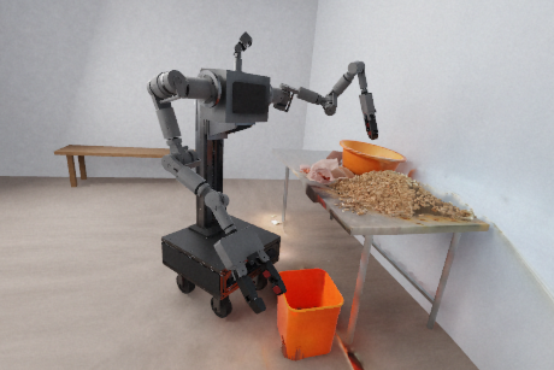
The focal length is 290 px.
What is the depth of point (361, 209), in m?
1.50
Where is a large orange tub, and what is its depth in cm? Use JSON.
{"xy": [366, 156], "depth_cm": 192.6}
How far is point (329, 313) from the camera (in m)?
1.43
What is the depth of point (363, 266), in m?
1.46
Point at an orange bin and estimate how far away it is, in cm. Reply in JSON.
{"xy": [312, 323], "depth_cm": 142.3}
